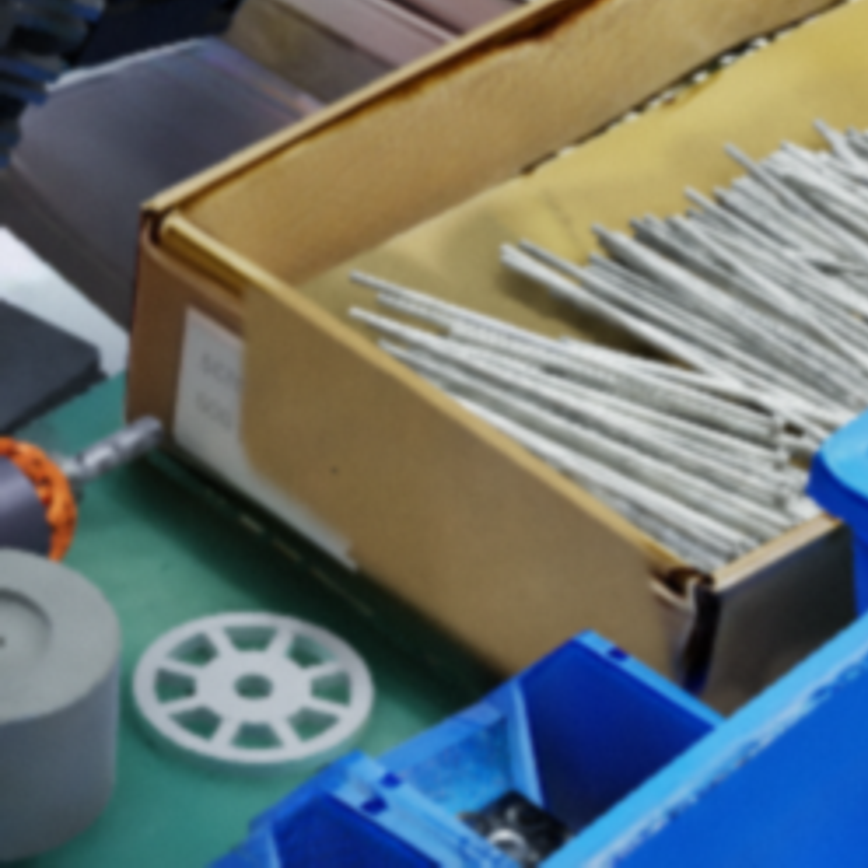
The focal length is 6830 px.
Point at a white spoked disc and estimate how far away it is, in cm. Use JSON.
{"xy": [218, 701], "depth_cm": 211.6}
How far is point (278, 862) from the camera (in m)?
2.016
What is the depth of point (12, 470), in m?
2.138
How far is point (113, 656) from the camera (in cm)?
204.9
